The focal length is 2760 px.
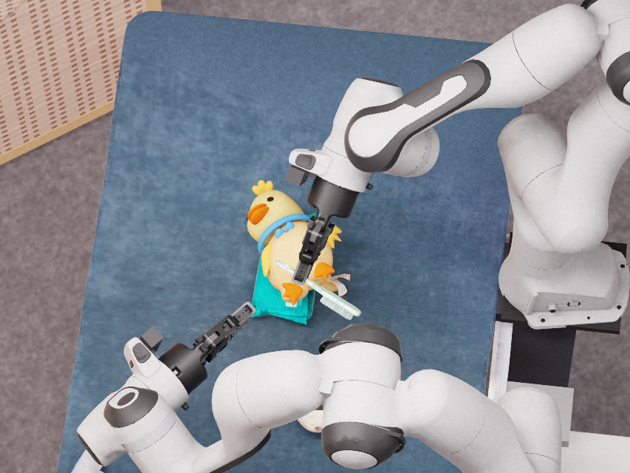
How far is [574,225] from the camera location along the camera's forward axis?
437.3cm

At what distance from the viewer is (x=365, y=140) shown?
423.5cm

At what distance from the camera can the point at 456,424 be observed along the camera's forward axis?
4.020 m

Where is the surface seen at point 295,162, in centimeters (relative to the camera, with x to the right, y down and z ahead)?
(-3.2, -11.8, 438.0)

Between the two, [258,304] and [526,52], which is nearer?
[526,52]

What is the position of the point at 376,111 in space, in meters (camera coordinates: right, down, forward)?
(0.094, -0.191, 4.245)

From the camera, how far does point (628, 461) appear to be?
520.3cm

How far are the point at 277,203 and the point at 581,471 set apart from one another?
91.1cm

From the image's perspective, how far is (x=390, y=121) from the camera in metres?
4.229

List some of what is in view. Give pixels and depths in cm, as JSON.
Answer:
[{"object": "light green brush", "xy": [337, 306], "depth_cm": 441.5}]

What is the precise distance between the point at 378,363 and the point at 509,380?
96.8 cm

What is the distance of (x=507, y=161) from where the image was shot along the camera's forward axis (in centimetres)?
446.4

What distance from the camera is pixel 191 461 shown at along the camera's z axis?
4.239m

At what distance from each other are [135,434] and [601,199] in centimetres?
83.1

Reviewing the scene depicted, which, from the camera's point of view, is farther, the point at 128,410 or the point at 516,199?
the point at 516,199

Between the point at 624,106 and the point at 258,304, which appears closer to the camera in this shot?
the point at 624,106

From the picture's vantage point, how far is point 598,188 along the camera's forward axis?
437.5 centimetres

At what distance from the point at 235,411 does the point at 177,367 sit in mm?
303
